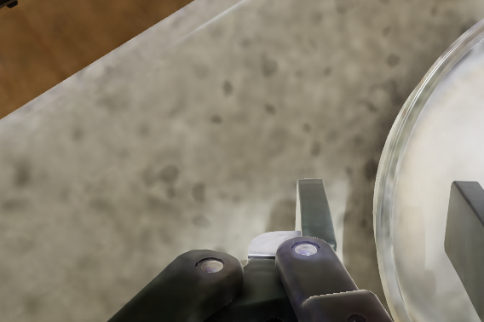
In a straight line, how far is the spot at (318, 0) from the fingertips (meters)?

0.067 m

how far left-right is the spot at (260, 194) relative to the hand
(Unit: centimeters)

3.5 cm left

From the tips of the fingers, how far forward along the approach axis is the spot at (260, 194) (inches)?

0.7 in

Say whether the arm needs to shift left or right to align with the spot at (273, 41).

Left

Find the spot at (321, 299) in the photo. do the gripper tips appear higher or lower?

Higher

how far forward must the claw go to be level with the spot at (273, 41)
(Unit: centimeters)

3.1 cm

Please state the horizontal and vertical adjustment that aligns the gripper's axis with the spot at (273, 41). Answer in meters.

0.031 m left, 0.042 m up

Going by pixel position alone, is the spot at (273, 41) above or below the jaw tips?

Above

